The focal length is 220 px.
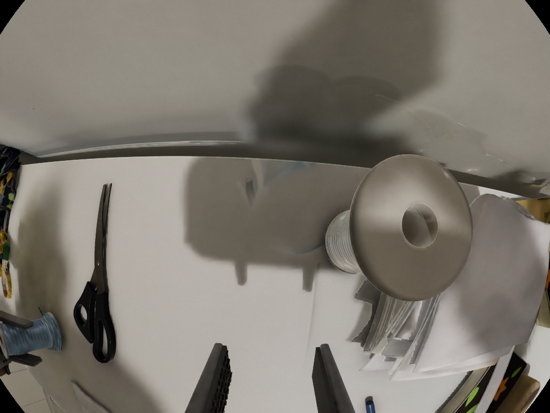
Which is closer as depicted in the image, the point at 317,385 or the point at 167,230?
the point at 317,385

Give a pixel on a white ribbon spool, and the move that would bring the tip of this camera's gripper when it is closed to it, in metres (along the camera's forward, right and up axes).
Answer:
(416, 209), offset (-0.021, 0.057, 0.080)

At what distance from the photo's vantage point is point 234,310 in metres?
0.17

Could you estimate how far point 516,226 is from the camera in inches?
2.94

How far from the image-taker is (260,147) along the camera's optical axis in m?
0.26

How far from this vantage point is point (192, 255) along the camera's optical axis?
183 mm

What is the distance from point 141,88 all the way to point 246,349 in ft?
0.80

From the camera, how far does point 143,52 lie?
0.11m

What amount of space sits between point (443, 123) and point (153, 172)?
281mm

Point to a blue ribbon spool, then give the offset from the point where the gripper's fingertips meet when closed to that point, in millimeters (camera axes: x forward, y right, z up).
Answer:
(50, 321), offset (82, -333, -90)

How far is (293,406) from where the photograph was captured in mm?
144

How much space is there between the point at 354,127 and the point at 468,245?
0.15 metres

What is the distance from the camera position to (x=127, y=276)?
0.19 metres

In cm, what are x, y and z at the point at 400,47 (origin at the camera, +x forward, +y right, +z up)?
(9.1, 7.3, 9.2)

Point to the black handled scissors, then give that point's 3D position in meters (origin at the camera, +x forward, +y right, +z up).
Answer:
(89, 334), at (0.170, -0.222, -0.152)

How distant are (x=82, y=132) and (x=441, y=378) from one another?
0.54 metres

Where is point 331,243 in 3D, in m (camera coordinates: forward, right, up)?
(0.150, 0.039, -0.026)

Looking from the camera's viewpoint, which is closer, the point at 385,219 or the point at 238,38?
the point at 385,219

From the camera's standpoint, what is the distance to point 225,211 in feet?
0.61

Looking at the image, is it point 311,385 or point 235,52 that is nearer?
point 235,52
